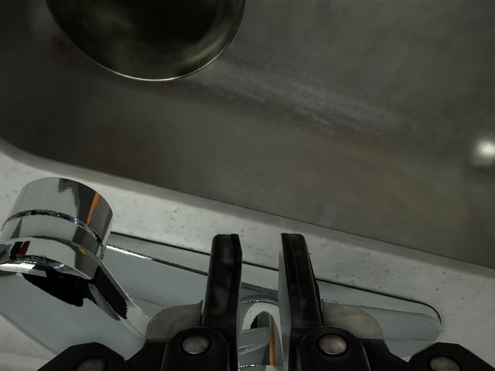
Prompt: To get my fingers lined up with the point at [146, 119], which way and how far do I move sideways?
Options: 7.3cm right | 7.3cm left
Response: 7.3cm left

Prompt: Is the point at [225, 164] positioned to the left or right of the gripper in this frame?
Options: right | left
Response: left

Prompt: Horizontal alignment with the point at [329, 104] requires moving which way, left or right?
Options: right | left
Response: right

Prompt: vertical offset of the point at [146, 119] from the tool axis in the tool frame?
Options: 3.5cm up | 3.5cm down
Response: 3.5cm down

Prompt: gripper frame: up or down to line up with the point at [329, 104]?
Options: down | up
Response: down

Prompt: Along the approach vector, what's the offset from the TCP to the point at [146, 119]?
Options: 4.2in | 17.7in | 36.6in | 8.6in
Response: 8.6in

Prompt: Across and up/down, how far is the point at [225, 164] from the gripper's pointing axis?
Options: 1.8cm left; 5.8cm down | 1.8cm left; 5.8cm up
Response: 1.8cm left; 5.8cm down

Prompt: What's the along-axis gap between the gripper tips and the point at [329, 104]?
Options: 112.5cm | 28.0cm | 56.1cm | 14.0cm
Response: 28.0cm

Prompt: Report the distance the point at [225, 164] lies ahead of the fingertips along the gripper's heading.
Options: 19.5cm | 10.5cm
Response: 19.5cm

